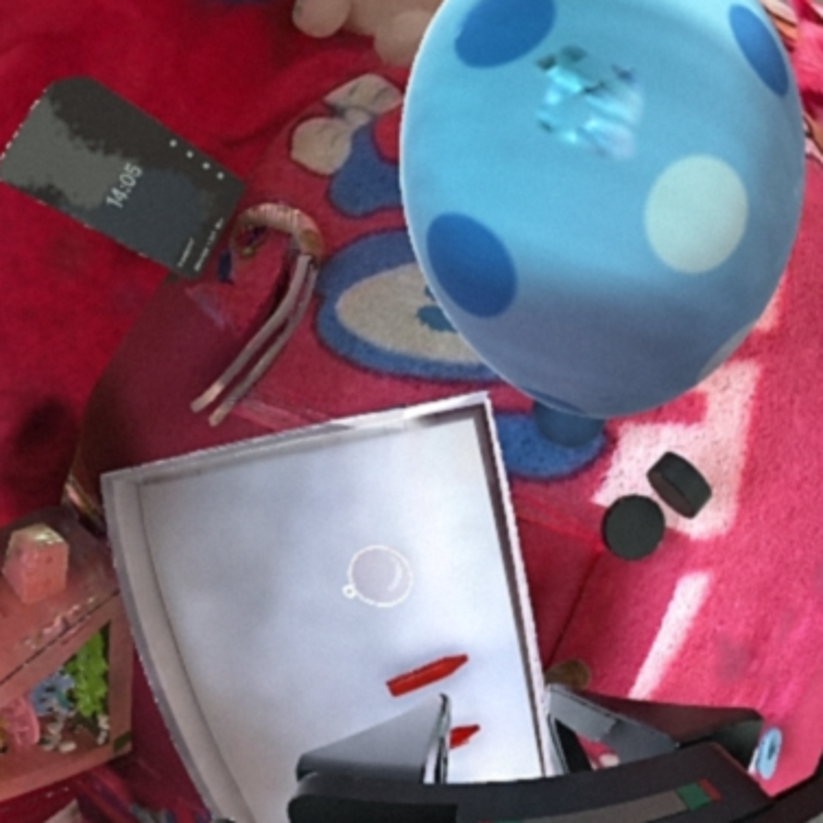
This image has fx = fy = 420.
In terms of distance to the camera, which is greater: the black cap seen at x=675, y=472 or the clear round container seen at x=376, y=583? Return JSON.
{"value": "clear round container"}
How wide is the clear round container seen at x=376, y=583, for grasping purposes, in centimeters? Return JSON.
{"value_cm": 2.9}
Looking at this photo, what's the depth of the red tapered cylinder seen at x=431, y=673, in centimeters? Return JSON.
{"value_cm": 17.3}
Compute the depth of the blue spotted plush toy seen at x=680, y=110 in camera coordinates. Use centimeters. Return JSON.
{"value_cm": 4.0}
